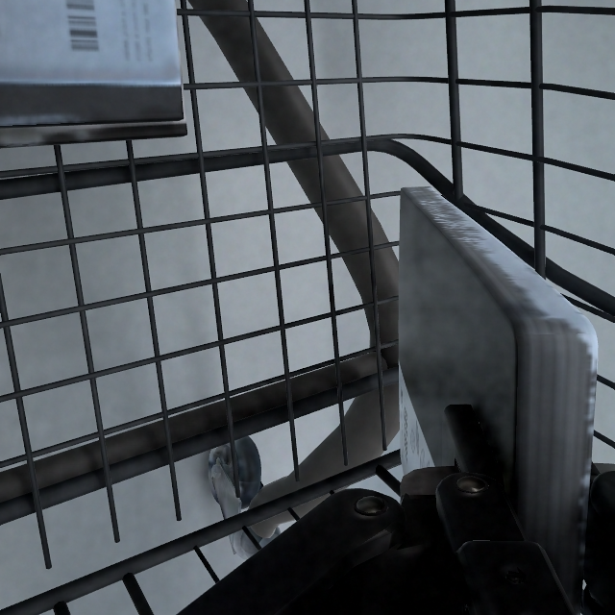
Please tell me the depth of the black shopping cart seen at (234, 473) as seen from the camera. Use centimeters.
32.4 centimeters
In the actual world, the black shopping cart seen at (234, 473) is how far from the surface at (292, 108) in centimeters?
19.9 centimeters
How far away from the viewer does the surface at (292, 108) sit in centimeters?
38.4 centimeters
What is the depth value of the surface at (27, 90) in centimeters?
21.8 centimeters
What's the difference between how far the surface at (87, 69) is and how far the surface at (468, 572) is from the camera in centimeters?
13.5 centimeters
Work out how far the surface at (575, 357) is from the camera's viewpoint. Use centimeters.
11.1 centimeters
Depth reading at the surface at (184, 164) in centimeters?
28.8 centimeters
What is the distance between the camera and the surface at (567, 501) in centimeters?
11.9 centimeters
